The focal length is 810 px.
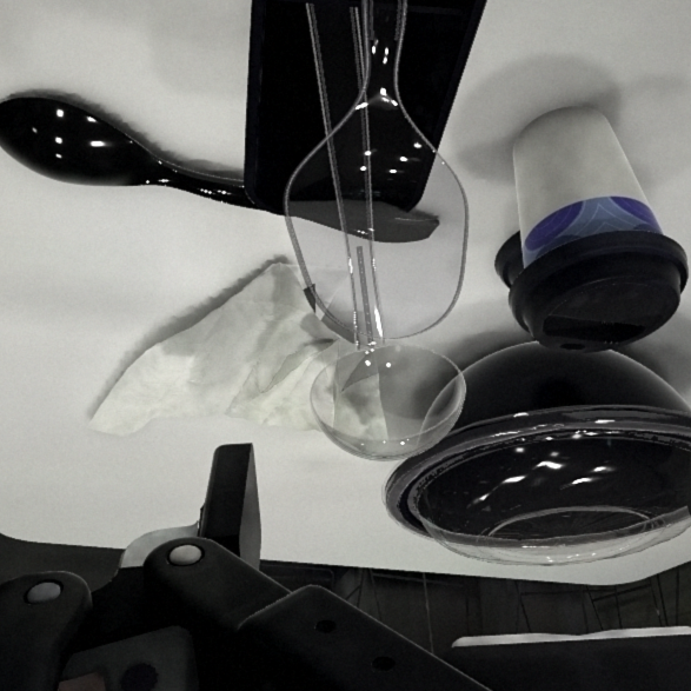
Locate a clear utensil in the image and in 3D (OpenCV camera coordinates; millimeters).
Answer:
(380,272), at (10, -21, 241)

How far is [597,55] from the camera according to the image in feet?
1.256

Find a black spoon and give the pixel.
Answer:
(67, 145)

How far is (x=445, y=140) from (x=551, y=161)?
0.058 m

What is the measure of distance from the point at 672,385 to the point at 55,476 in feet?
1.885

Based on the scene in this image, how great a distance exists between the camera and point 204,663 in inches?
4.43

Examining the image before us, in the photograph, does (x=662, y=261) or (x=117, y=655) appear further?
(x=662, y=261)

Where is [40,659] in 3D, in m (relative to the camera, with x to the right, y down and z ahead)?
(-0.036, 0.037, 0.093)

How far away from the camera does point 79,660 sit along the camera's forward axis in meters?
0.104

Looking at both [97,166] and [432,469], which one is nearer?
[97,166]

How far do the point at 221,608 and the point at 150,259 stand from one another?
1.380 feet

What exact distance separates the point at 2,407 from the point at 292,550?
481 mm

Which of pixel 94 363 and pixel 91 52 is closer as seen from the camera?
pixel 91 52

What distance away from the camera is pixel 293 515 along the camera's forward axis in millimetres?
919

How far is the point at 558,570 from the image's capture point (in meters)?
1.159

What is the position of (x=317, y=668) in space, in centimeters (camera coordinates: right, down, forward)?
(-0.3, 3.4, 8.4)

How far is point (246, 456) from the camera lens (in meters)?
0.148

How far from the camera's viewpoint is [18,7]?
34.4 centimetres

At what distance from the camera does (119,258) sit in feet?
1.629
